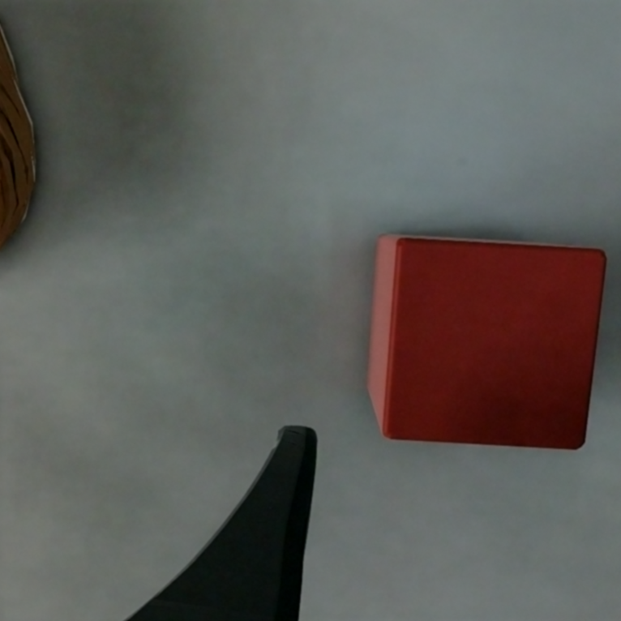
distance from camera to the red cube @ 510,315 - 152 mm
the spot at pixel 600,25 depth estimate - 190 mm
Euclidean the red cube @ 510,315–the spot at pixel 230,482 - 108 mm
the spot at pixel 62,600 distance to camera - 217 mm
the spot at pixel 150,399 z-depth - 207 mm
the spot at pixel 230,482 range from camera - 210 mm
depth of the spot at pixel 203,386 - 206 mm
the spot at pixel 608,78 depth estimate - 192 mm
